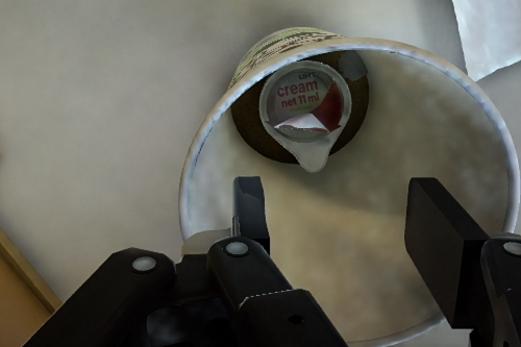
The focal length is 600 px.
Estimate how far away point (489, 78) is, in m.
0.26
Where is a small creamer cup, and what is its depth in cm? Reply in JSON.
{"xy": [313, 88], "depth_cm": 23.9}
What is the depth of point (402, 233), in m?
0.20
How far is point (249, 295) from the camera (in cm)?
10.4
